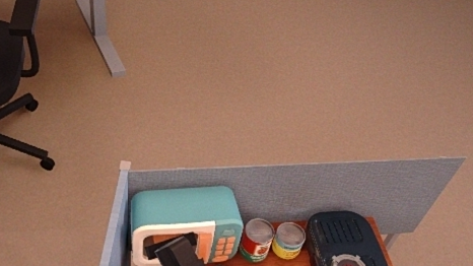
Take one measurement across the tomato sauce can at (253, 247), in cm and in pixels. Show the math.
Real size ≈ 6.3 cm
Edge pixels: (240, 244), (267, 251)
Size in pixels = √((267 − 240)² + (251 − 244)²) = 28 px
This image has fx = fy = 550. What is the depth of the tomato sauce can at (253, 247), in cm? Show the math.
Distance from the camera = focal length × real size / size in pixels = 550 × 6.3 / 28 = 123.8 cm
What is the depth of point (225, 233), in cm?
114.5
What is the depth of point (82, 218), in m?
2.15
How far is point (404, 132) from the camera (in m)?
2.64
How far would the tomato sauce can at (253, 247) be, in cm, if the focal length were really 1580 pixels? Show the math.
Distance from the camera = focal length × real size / size in pixels = 1580 × 6.3 / 28 = 355.5 cm
